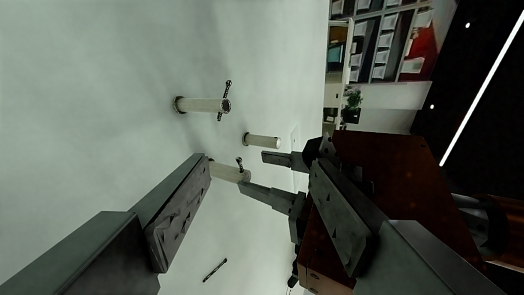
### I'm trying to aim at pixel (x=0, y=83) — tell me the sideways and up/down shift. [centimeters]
13 left, 4 up

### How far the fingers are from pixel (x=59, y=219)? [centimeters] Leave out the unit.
14

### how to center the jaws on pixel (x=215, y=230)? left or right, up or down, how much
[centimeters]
7 left, 18 down

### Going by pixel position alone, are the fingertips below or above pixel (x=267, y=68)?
below

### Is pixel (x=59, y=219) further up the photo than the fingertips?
no

